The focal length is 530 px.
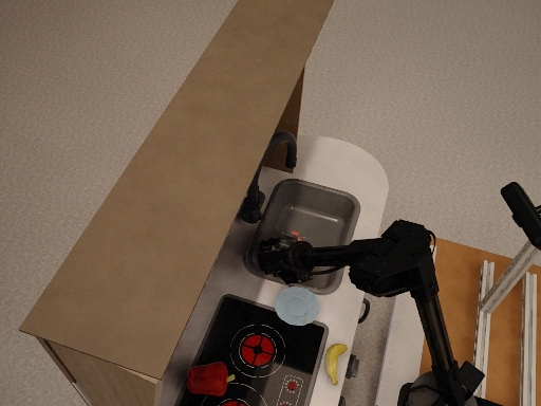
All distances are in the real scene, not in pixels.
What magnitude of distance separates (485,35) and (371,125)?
2.812ft

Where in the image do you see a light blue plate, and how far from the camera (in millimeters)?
(297, 305), 915 millimeters

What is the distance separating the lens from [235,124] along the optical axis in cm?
58.4

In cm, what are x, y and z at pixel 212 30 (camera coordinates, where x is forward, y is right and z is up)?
(235.2, -25.8, 77.3)

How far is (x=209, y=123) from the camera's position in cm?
58.3

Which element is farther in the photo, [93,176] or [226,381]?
[93,176]

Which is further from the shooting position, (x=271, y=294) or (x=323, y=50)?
(x=323, y=50)

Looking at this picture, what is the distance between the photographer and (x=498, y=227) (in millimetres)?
1739

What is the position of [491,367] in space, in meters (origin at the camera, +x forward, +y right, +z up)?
(0.915, 0.385, -0.286)

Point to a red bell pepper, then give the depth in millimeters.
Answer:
(216, 385), 782 millimeters

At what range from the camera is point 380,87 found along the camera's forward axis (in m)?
2.156

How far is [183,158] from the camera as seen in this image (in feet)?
1.804

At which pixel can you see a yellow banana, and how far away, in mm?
[334, 350], 850 mm

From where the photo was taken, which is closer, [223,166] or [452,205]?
[223,166]

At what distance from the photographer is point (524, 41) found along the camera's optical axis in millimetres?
2391

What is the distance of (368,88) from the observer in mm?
2149

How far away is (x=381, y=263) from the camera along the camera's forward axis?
0.595 metres

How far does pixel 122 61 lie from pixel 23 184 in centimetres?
70.4

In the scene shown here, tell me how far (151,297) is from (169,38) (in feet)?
6.708

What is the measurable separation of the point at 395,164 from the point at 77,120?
3.901 feet
